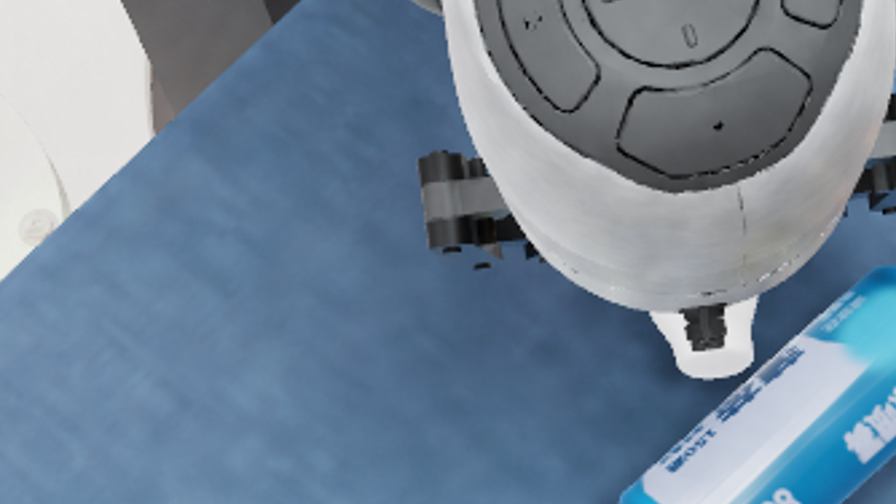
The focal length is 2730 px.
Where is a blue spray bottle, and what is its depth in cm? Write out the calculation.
Pixel: (709, 481)
Edges: (746, 381), (849, 494)
Span in the image = sqrt((849 - 746)^2 + (494 - 381)^2) = 153 px
Real span: about 4.4 cm
Distance from the camera = focal length * real span / span in the image = 2730 * 4.4 / 153 = 78.5 cm
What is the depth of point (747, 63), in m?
0.475
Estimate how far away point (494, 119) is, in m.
0.490
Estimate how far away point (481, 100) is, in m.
0.491
